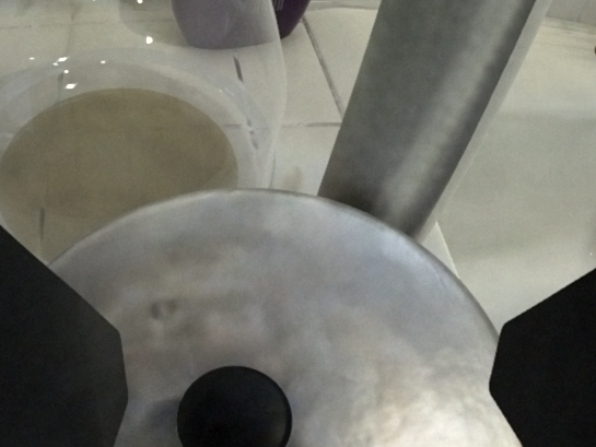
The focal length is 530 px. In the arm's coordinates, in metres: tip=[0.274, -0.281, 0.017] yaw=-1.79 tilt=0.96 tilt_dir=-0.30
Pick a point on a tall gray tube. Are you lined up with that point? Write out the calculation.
Tall gray tube: pixel (393, 156)
Spot straight below the gripper: (281, 420)
Offset right in the image ≈ 0.039 m
Offset up in the image ≈ 0.083 m
Image right, in the arm's axes = (cos(yaw), sin(yaw)) = (cos(-1.79), sin(-1.79)) = (-0.217, -0.976)
Image up, in the arm's axes = (-sin(yaw), cos(yaw)) = (0.976, -0.217)
Move = offset right * image right + offset up * image up = 0.039 * (-0.217, -0.976) + 0.083 * (0.976, -0.217) = (0.073, -0.056) m
New position = tip + move = (0.274, -0.281) + (0.073, -0.056) = (0.347, -0.337) m
Distance to move = sqrt(0.073^2 + (-0.056)^2) = 0.092 m
Lined up (within 0.02 m)? 0.092 >= 0.02, so no
